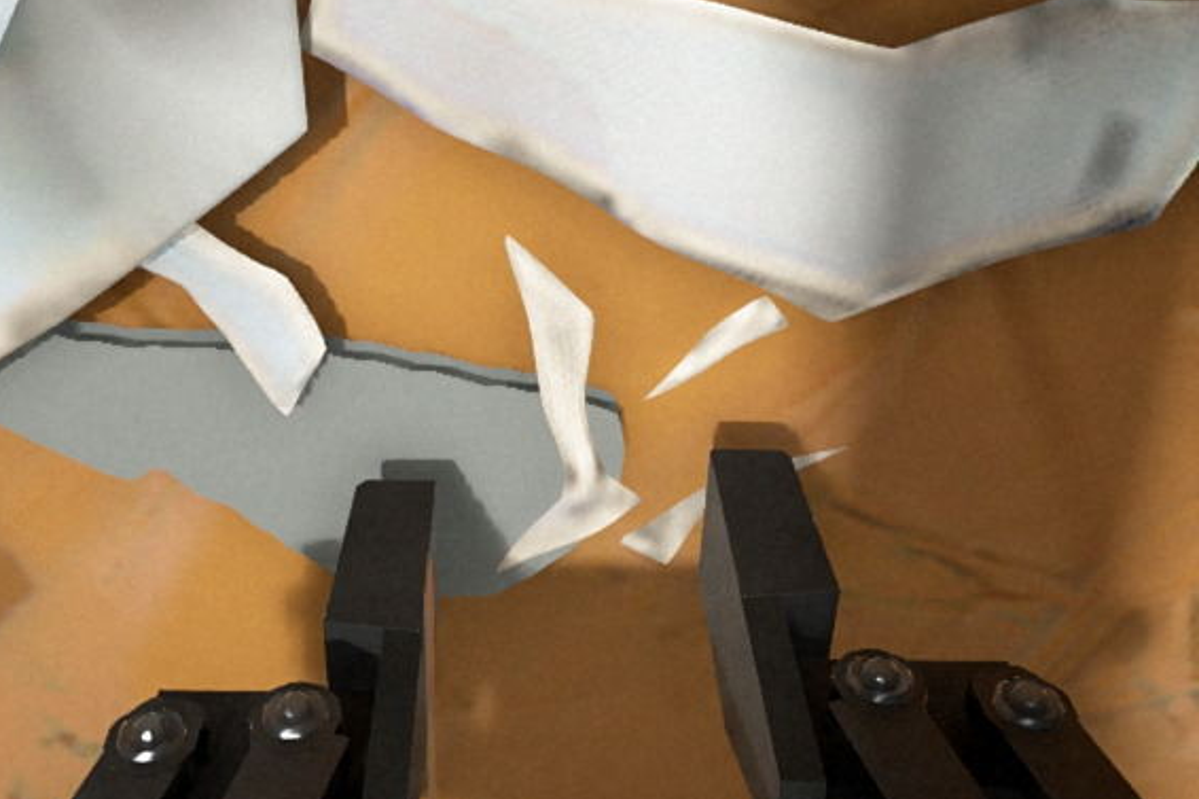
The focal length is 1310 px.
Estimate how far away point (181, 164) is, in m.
0.106
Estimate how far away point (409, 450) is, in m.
0.128
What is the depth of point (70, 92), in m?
0.103
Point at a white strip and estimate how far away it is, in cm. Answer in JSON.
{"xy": [596, 98], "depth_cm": 10.7}
